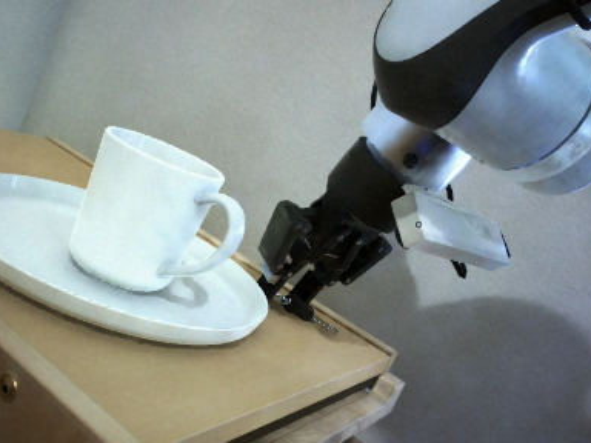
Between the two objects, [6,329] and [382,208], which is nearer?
[6,329]

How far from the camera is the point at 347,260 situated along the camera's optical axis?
588 millimetres

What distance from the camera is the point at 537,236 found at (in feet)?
2.258

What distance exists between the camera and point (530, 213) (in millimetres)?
693

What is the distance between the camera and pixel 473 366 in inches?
27.95

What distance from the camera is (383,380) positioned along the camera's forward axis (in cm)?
61.9

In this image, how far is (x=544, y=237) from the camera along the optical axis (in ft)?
2.249

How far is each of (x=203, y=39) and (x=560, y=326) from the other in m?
0.576

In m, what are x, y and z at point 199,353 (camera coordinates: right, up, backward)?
(-0.066, -0.090, -0.444)

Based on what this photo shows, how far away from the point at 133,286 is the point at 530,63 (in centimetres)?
29.4

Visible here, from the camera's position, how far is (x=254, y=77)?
85.4 centimetres

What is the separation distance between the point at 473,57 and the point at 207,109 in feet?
1.913

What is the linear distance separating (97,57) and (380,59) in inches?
27.90

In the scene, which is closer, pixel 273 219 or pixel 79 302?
pixel 79 302

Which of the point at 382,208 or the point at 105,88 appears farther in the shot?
the point at 105,88

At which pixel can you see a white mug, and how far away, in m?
(125, 228), 0.443 m

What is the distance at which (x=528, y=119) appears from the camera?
1.253 ft

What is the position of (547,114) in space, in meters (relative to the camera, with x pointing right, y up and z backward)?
(0.144, 0.061, -0.383)
